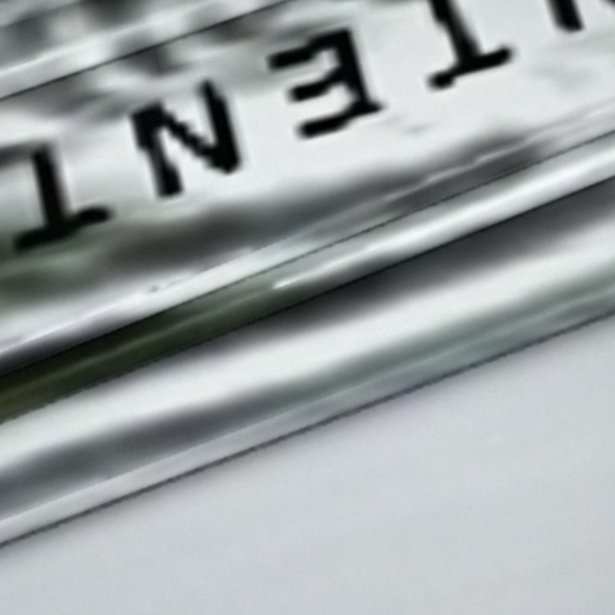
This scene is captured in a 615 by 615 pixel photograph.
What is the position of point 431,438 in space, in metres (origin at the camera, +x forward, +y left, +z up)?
(0.504, -0.013, -0.014)

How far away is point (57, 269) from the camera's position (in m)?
0.513

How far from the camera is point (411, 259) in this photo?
51.6 cm

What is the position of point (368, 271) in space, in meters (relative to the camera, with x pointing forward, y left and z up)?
(0.515, -0.007, 0.004)

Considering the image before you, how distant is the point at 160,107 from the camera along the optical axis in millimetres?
528

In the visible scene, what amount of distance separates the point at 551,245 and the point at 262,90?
39 millimetres

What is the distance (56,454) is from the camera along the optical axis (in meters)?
0.506

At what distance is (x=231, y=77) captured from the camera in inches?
20.84

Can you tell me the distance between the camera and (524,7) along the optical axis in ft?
1.736

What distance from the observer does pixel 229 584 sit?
19.49 inches

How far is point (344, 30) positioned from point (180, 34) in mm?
19

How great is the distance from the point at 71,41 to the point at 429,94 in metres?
0.042

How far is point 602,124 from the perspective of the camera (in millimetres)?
517

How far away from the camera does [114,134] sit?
52.6 cm

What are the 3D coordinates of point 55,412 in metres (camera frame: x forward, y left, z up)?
(0.510, 0.028, -0.011)

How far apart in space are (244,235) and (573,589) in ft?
0.186

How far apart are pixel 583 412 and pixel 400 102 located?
0.043m

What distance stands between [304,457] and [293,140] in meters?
0.038
